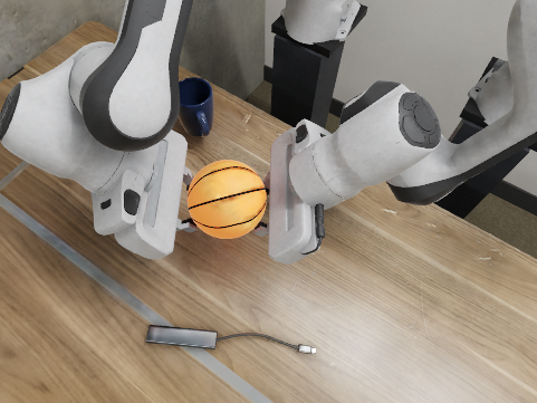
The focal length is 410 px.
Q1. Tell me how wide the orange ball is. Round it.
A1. 12 centimeters

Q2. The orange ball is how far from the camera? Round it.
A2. 57 centimeters

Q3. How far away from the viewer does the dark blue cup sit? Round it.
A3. 80 centimeters

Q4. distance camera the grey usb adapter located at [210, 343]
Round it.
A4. 65 centimeters

